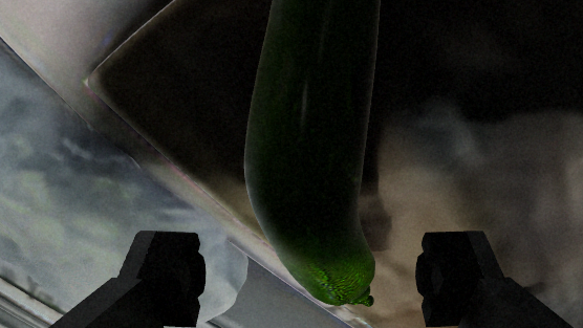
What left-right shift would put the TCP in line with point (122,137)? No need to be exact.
Close to 8 centimeters to the left.
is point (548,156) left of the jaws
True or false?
false
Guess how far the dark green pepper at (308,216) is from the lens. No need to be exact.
It's roughly 11 centimeters from the lens.
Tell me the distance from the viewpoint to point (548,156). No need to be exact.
Close to 14 centimeters.
